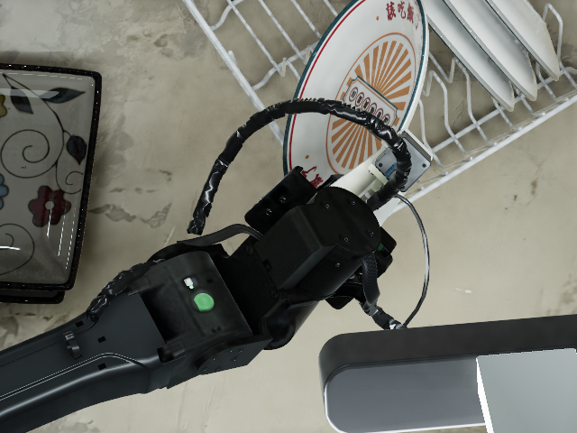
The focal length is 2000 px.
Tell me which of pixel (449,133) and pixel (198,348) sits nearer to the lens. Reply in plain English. Pixel (198,348) is in front.
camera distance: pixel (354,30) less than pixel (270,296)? Nope.
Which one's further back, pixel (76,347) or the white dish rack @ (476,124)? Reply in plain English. That would be the white dish rack @ (476,124).
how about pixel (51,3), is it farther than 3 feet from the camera Yep.
